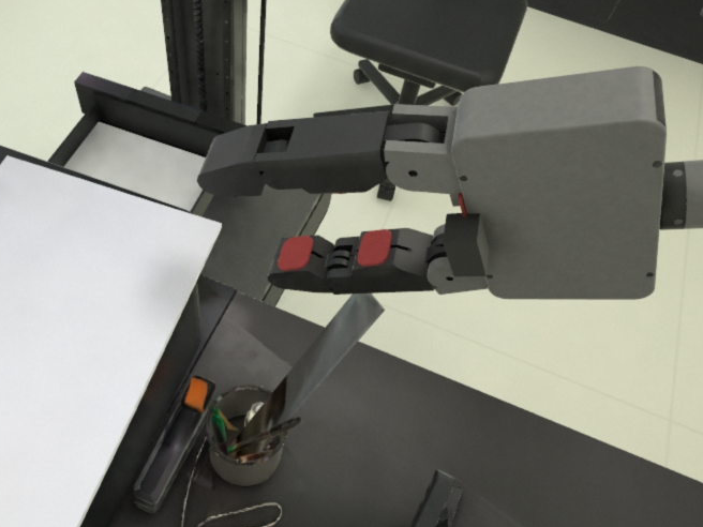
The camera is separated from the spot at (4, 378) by 48 centimeters.
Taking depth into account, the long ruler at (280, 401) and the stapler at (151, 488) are 17 centimeters apart.
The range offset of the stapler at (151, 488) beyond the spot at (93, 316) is 19 centimeters.
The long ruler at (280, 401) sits 71 centimeters from the camera.
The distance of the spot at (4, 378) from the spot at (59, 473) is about 9 centimeters.
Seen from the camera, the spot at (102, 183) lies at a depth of 69 centimeters.
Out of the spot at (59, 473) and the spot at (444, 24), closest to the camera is the spot at (59, 473).
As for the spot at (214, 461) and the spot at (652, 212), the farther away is the spot at (214, 461).
